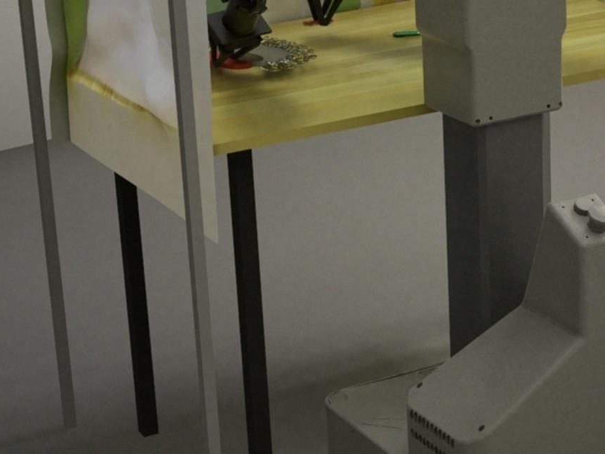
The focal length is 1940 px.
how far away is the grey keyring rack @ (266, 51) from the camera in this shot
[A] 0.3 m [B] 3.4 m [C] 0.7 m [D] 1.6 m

[B]

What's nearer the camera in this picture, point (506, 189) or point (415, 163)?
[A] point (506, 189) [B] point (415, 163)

[A]

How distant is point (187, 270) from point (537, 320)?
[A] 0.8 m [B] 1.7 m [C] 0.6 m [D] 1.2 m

[B]

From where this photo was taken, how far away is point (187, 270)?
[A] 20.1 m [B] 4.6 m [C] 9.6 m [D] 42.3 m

[B]

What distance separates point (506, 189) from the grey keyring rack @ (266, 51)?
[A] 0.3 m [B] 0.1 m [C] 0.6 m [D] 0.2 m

[C]

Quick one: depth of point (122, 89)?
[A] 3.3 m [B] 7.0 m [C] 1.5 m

[A]

